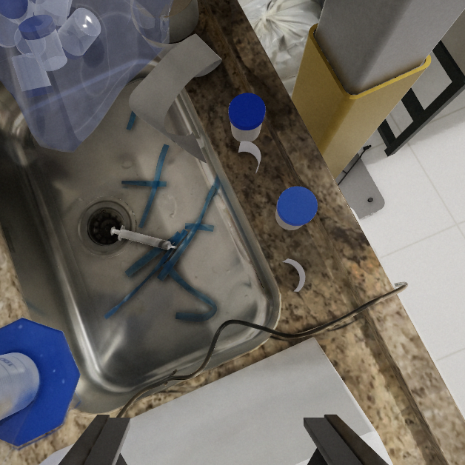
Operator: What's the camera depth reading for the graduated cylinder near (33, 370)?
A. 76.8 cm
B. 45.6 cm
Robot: B
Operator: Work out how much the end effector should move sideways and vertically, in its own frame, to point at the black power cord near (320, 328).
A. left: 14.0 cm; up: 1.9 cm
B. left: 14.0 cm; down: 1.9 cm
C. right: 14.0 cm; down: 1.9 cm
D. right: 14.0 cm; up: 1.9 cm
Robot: C
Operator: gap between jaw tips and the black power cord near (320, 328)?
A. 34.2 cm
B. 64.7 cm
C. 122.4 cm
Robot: A
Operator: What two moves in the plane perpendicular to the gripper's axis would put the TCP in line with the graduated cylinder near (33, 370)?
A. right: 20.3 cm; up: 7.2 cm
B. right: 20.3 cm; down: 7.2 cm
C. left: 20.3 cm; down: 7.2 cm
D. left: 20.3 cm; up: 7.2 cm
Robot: C
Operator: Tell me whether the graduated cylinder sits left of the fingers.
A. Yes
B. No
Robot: A
